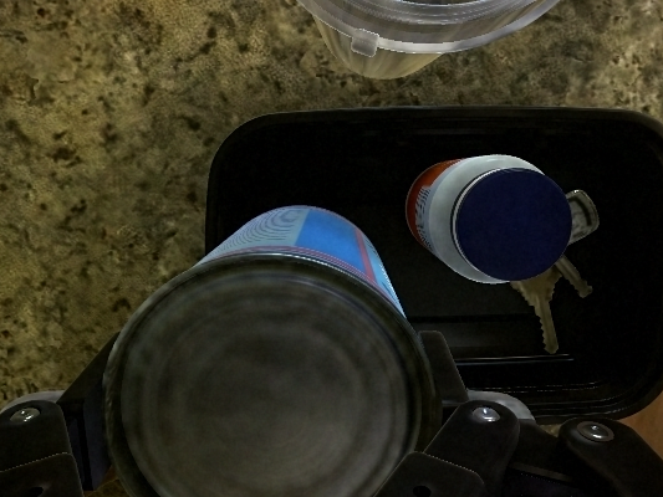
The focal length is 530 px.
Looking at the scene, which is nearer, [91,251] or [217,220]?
[217,220]

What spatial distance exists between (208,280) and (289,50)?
0.199 meters

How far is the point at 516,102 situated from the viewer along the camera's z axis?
282 millimetres

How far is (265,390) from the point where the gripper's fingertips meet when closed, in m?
0.034

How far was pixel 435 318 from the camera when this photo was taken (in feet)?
0.965

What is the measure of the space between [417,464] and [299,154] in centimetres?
21.9

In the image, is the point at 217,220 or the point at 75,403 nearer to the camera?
the point at 75,403

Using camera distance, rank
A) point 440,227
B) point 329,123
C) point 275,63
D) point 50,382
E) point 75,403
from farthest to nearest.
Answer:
1. point 50,382
2. point 275,63
3. point 329,123
4. point 440,227
5. point 75,403

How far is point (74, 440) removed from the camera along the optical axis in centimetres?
10.7

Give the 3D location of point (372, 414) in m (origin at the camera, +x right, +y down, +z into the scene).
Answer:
(0.009, 0.037, 0.120)

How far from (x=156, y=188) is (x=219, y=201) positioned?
0.196ft

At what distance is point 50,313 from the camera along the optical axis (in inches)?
11.83

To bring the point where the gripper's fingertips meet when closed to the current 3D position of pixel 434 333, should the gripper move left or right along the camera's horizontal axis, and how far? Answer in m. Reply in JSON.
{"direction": "right", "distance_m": 0.041}

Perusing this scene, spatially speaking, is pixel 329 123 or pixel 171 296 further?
pixel 329 123

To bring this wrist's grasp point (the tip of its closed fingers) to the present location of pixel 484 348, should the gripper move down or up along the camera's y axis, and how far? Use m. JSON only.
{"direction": "down", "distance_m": 0.027}

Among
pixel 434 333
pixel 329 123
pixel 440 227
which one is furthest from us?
pixel 329 123

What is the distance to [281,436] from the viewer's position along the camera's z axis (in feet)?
0.399

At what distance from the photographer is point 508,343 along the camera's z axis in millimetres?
298

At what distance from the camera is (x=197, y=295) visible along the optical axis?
115mm

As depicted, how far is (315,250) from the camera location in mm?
126

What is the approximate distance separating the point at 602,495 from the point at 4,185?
1.024 ft

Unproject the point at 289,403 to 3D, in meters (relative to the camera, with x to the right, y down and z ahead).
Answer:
(-0.010, 0.035, 0.120)

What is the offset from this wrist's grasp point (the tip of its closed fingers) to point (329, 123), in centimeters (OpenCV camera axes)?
(1.2, -8.7, 9.2)

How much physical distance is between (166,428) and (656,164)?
0.801 feet

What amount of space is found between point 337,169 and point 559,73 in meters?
0.127

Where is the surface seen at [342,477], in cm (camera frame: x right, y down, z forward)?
(0.3, 5.3, 12.3)

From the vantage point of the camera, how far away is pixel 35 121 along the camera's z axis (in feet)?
0.940
